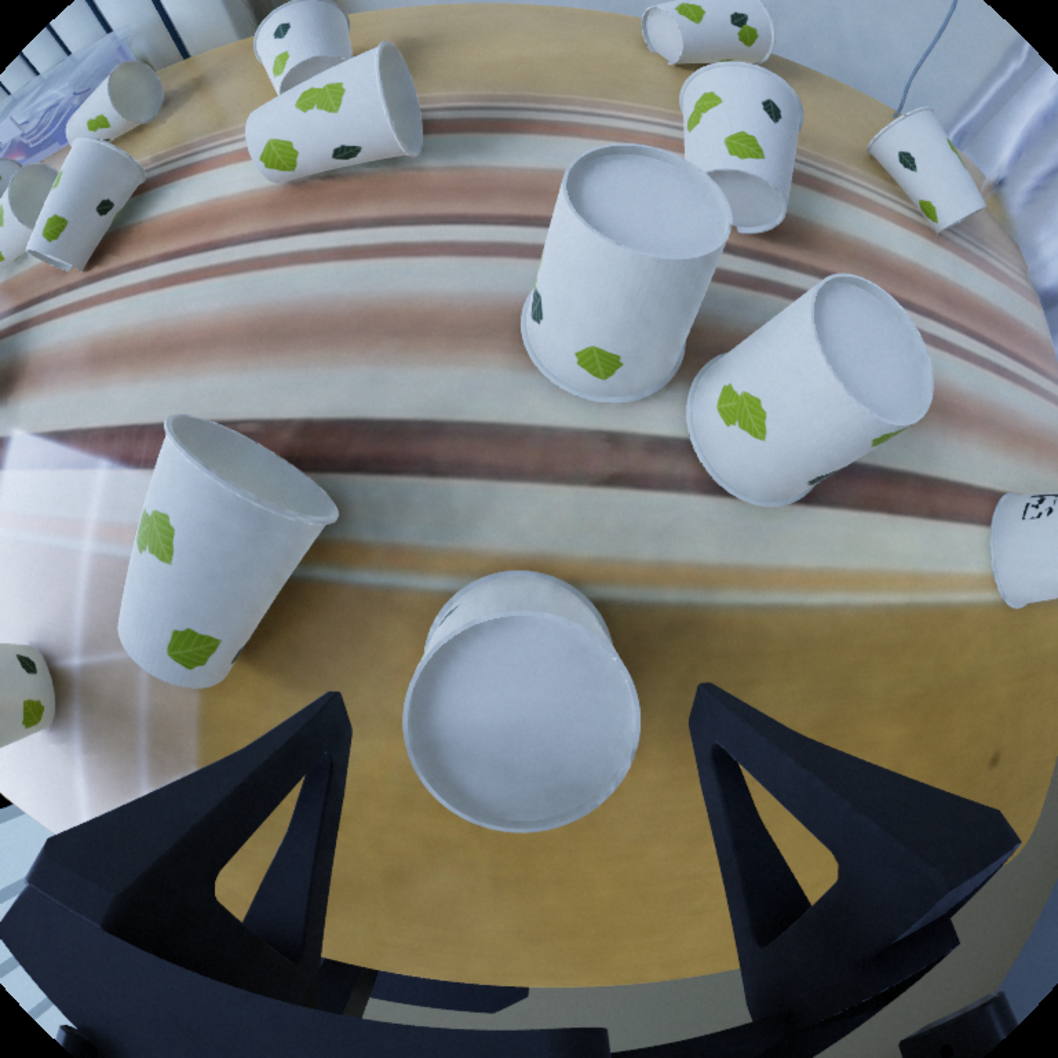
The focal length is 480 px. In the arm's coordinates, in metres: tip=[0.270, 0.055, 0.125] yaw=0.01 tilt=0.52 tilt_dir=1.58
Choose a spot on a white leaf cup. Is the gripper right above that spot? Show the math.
White leaf cup: pixel (734, 115)
Going straight down, the gripper lands at: (518, 663)
Error right in the picture ~ 0.107 m
Error up in the picture ~ 0.243 m
Picture right, in the arm's axes = (cos(yaw), sin(yaw)) = (cos(0.01), sin(0.01)) = (1.000, 0.010)
Picture up, in the arm's axes = (-sin(yaw), cos(yaw)) = (-0.010, 1.000)
Move = error right * picture right + error up * picture up = 0.107 * (1.000, 0.010) + 0.243 * (-0.010, 1.000) = (0.105, 0.244) m
New position = tip + move = (0.270, 0.055) + (0.105, 0.244) = (0.375, 0.299) m
Length of the move = sqrt(0.105**2 + 0.244**2) = 0.266 m
Lined up (within 0.02 m)? 0.266 >= 0.02, so no
